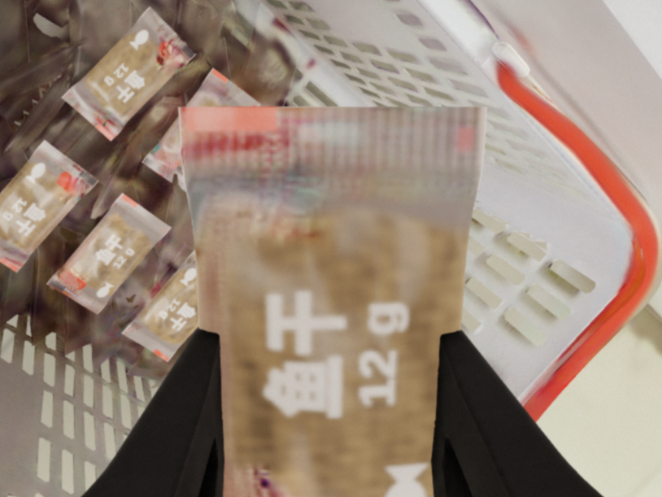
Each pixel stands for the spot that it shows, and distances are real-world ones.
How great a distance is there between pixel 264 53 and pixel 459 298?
1.409 ft

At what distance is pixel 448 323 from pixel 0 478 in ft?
1.160

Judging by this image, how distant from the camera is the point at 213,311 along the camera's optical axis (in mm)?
104

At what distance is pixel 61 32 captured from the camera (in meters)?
0.454

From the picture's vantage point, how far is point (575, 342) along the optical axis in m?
0.421

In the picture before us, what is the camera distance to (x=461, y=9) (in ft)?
1.051

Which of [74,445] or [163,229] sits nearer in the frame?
[74,445]

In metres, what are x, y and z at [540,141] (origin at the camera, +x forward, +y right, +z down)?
(0.367, 0.095, -0.049)

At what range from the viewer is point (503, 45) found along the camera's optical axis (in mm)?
322

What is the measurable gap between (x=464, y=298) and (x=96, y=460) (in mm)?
234

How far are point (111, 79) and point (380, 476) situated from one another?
1.269 feet

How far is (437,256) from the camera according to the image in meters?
0.102

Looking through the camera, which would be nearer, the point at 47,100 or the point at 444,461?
the point at 444,461

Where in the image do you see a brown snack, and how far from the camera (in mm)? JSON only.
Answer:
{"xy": [121, 236], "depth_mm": 477}

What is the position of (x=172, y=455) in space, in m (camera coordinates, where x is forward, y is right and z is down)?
(0.080, -0.016, 0.021)

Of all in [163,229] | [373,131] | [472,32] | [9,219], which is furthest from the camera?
[163,229]

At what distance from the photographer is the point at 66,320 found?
493 mm

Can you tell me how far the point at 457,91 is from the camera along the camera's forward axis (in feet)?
1.268
